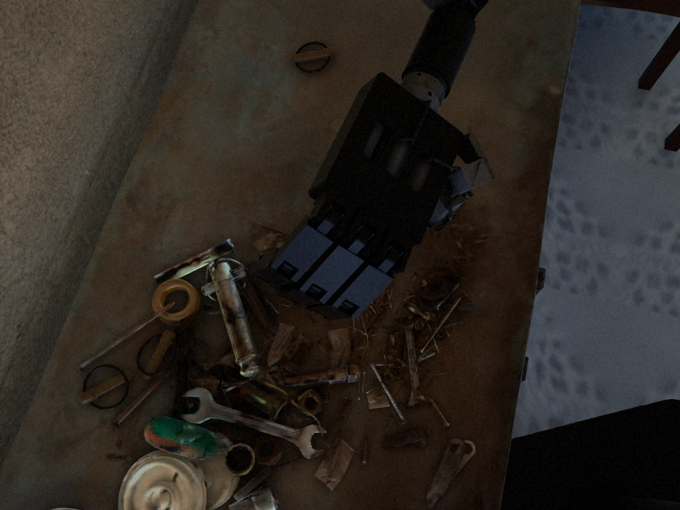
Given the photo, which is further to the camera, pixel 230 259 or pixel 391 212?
pixel 230 259

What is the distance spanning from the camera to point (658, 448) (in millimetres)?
1546

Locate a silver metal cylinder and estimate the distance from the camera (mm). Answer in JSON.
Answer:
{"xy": [249, 363], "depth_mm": 623}

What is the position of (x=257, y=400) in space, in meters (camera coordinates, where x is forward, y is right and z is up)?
(0.614, -0.086, -0.152)

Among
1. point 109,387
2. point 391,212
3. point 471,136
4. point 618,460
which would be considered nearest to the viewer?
point 391,212

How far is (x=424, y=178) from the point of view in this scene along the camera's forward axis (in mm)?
554

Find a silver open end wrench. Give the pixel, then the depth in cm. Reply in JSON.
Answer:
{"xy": [299, 440], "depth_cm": 60.9}

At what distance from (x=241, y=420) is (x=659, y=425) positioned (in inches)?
54.30

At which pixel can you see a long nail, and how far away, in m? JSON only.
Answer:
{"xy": [116, 422], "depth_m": 0.621}

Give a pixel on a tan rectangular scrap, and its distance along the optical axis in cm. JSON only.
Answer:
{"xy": [329, 469], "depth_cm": 60.4}

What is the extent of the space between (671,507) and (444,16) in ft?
3.39

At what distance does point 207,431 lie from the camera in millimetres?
596

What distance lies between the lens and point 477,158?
57.3 cm

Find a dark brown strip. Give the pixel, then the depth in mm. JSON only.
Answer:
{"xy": [262, 312], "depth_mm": 654}

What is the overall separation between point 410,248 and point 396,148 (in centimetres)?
9.6

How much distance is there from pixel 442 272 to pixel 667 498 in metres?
1.26

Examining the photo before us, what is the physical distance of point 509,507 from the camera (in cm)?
151.2

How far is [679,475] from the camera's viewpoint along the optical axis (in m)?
1.52

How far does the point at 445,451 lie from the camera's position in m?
0.60

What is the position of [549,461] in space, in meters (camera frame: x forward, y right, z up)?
(1.545, 0.551, -0.544)

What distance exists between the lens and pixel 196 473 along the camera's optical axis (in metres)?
0.59

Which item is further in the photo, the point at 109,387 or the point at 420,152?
the point at 109,387
